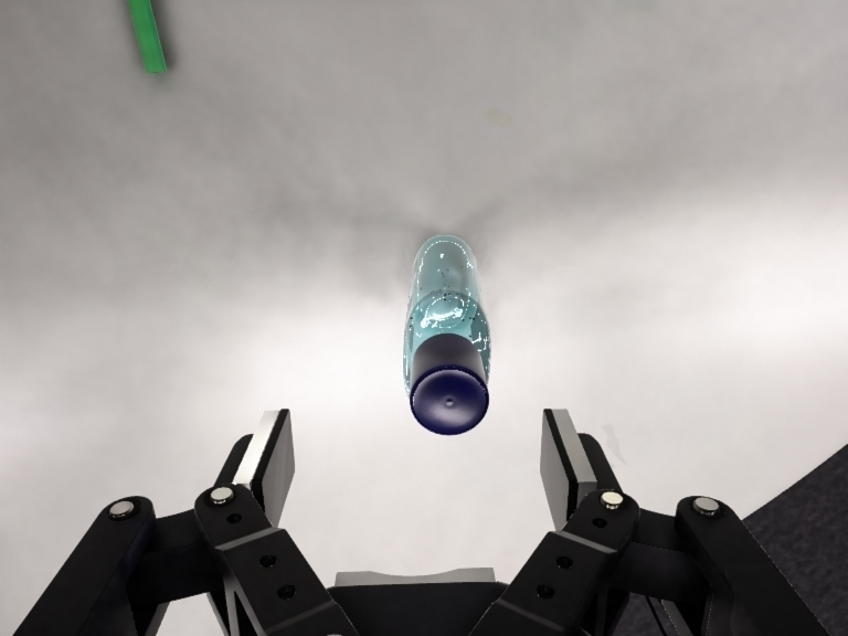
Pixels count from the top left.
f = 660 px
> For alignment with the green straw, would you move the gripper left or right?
Left.
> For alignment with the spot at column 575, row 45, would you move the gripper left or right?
Right.
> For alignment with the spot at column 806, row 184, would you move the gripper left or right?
Right.
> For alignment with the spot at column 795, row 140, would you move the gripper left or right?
Right.
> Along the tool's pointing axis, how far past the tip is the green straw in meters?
0.110 m.
